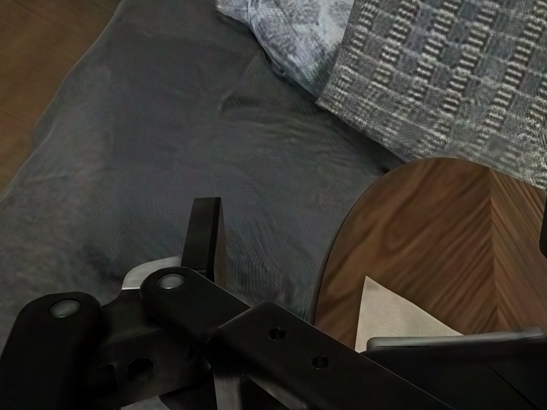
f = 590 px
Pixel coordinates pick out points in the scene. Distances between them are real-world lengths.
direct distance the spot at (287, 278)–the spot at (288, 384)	89.7 centimeters
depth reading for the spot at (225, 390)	9.6 centimeters
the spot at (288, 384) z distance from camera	8.1 centimeters
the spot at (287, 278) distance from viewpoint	97.3 centimeters
